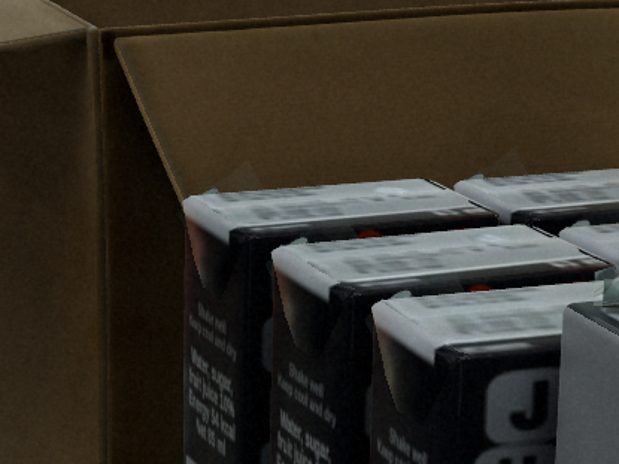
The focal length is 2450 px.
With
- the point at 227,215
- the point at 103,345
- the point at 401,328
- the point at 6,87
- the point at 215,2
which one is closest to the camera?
the point at 401,328

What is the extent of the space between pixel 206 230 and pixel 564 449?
0.102 metres

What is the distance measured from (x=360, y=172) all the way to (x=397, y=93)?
2.9cm

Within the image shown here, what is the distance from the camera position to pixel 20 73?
2.059 feet

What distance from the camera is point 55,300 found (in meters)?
0.616

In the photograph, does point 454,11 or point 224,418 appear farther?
point 454,11

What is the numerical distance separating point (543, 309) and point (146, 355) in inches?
9.46

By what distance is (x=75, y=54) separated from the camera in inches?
22.96

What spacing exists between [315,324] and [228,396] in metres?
0.041

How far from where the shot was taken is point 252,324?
1.345 ft

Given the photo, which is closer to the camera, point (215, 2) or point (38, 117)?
point (38, 117)

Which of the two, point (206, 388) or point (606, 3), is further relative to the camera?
point (606, 3)

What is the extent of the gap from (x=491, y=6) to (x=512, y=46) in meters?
0.013

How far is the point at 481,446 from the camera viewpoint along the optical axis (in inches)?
13.54

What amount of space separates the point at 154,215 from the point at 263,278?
177 mm

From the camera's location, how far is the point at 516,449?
0.346 metres

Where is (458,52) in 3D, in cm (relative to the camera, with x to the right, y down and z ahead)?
(3.6, -4.3, 59.4)

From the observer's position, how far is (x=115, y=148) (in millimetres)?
576

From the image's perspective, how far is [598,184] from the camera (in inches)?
17.60

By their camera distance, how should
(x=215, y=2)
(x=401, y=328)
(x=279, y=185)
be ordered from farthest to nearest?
(x=215, y=2) → (x=279, y=185) → (x=401, y=328)

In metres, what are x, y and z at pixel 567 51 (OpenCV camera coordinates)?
(0.064, -0.045, 0.604)

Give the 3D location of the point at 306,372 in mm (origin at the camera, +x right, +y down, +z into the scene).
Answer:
(0, 22, 390)

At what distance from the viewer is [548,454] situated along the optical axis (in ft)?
1.142
